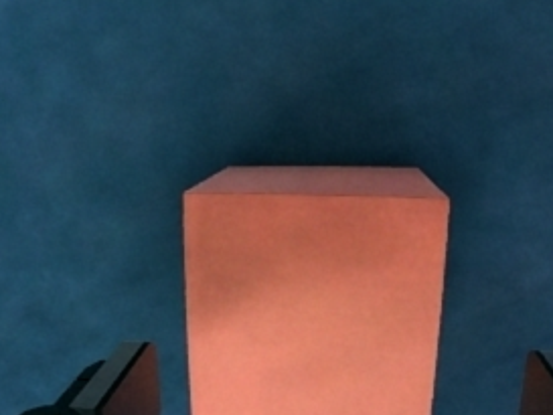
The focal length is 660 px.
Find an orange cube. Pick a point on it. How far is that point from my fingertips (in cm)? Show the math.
Where the fingertips would meet: at (341, 376), depth ≈ 15.4 cm
Orange cube: at (353, 347), depth ≈ 18.4 cm
Ahead = object depth - fingertip depth = 18.4 - 15.4 = 3.0 cm
Right of the fingertips ≈ 0.4 cm
Down from the fingertips ≈ -0.3 cm
Straight-line distance = sqrt(ahead^2 + right^2 + down^2) = sqrt(3.0^2 + 0.4^2 + (-0.3)^2) = 3.0 cm
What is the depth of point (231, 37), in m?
0.230
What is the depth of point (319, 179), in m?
0.205
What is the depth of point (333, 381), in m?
0.187
